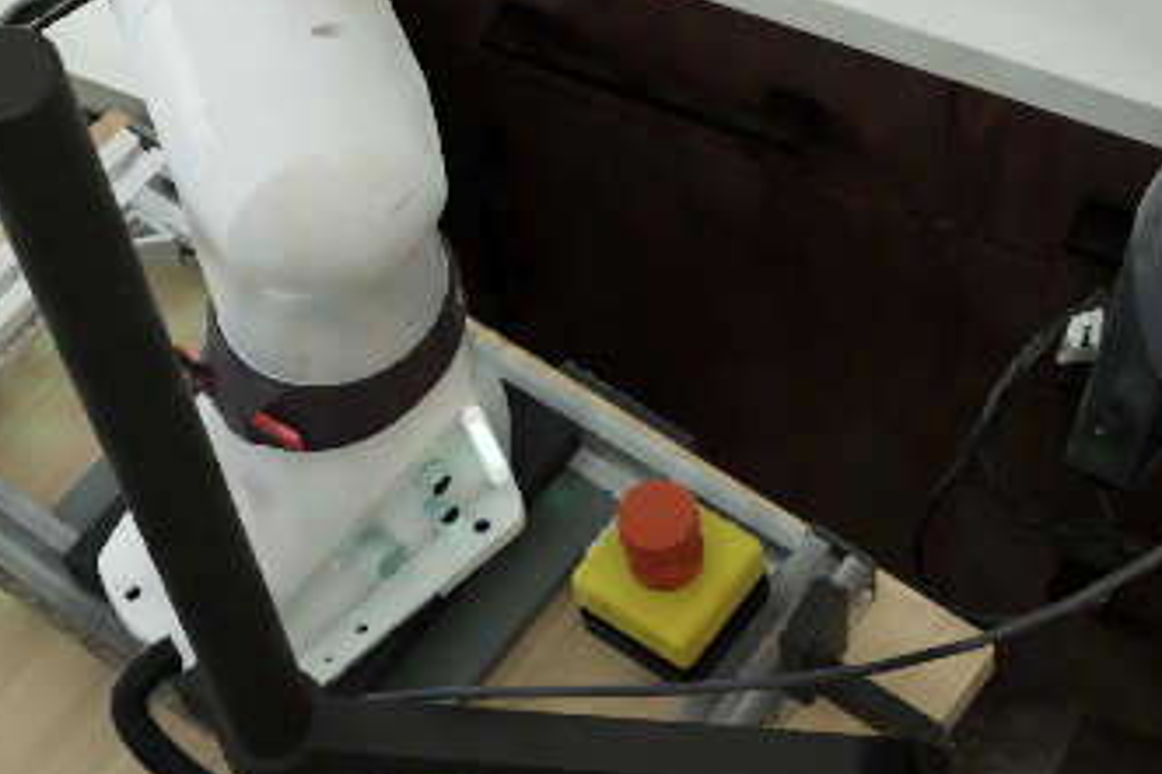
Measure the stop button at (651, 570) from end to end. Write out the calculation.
Real span ≈ 8.3 cm
Endpoints: (603, 536), (741, 634)
Apparent span = √((741 - 603)² + (634 - 536)²) = 169 px
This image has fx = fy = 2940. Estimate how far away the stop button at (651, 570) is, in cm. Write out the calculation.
Distance from the camera = focal length × real span / apparent span = 2940 × 8.3 / 169 = 144.4 cm
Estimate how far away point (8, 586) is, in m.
1.51
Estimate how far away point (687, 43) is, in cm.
179.3
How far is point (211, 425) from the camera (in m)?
1.40
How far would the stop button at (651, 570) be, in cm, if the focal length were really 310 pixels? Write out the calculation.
Distance from the camera = focal length × real span / apparent span = 310 × 8.3 / 169 = 15.2 cm
